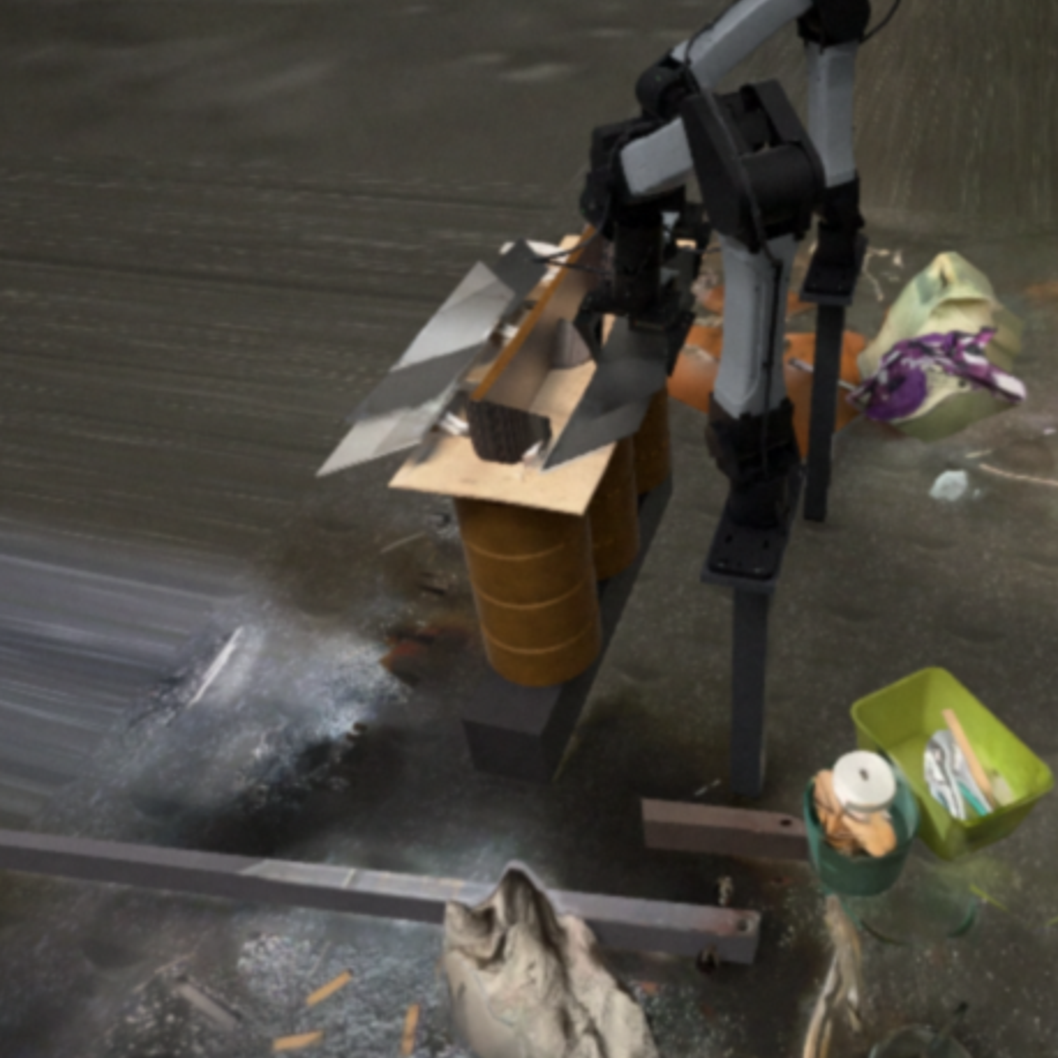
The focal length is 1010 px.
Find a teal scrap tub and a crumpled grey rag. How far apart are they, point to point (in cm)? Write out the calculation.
Teal scrap tub: pixel (842, 862), depth: about 127.0 cm
Crumpled grey rag: pixel (546, 978), depth: about 119.5 cm
Gap across the image: about 38.3 cm
Depth gap = 127.0 - 119.5 = 7.5 cm
Straight-line distance = sqrt(gap across the image^2 + depth gap^2) = sqrt(38.3^2 + 7.5^2) = 39.0 cm
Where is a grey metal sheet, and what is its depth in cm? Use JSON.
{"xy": [419, 389], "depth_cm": 130.2}
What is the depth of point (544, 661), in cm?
142.5
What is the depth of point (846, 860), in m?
1.261
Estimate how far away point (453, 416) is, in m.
1.294
